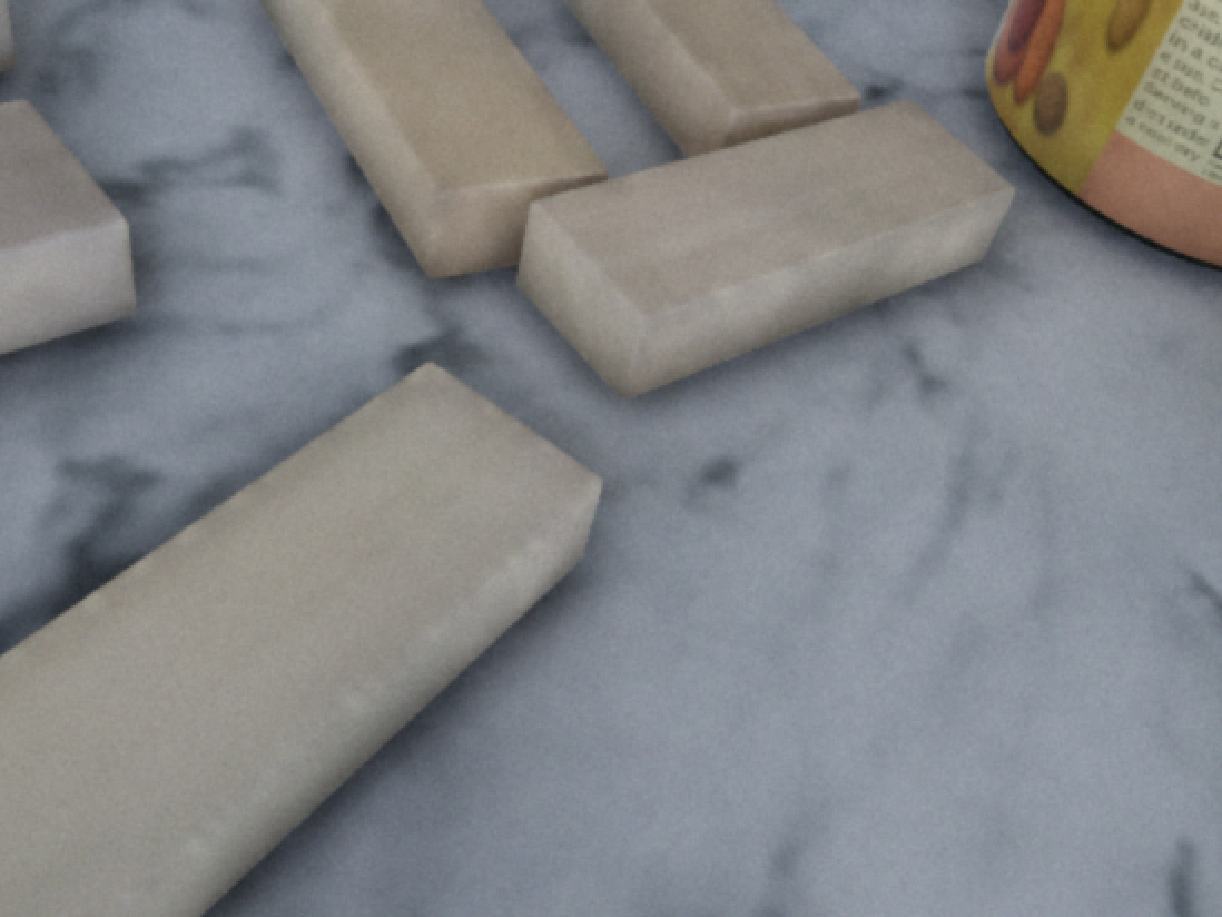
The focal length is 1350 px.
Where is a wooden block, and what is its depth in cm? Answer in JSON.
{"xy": [154, 693], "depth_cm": 11.9}
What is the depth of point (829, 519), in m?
0.176
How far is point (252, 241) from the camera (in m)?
0.180
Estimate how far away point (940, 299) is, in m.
0.213
